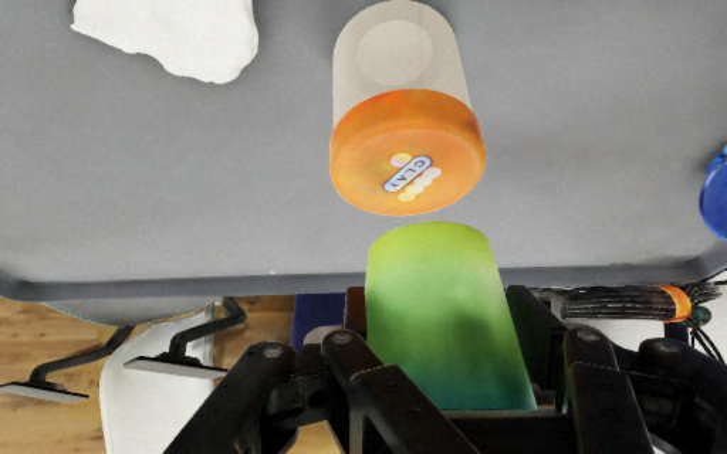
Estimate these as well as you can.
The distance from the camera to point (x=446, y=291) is 5.6 inches.
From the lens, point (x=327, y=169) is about 12.8 inches away.
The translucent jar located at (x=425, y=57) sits 7.4 inches from the camera.
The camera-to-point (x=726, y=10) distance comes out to 8.8 inches.
